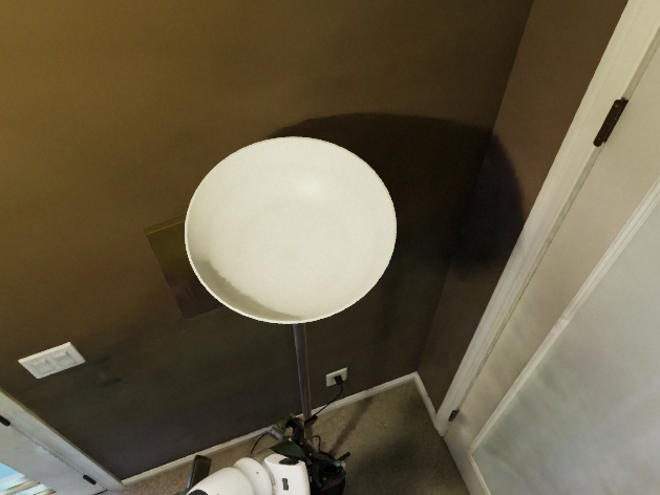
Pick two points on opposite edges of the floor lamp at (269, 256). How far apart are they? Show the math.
True size ≈ 26.1 cm
Opposite edges: (186, 214), (357, 300)
Apparent size = √((357 - 186)² + (300 - 214)²) = 191 px
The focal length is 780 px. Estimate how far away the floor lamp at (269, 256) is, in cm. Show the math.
Depth = focal length × true size / apparent size = 780 × 26.1 / 191 = 106.6 cm
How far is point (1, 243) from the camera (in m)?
1.26
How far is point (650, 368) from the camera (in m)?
1.26
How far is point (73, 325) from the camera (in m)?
1.59
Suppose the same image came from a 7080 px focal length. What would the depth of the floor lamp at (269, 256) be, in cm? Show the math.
Depth = focal length × true size / apparent size = 7080 × 26.1 / 191 = 967.5 cm
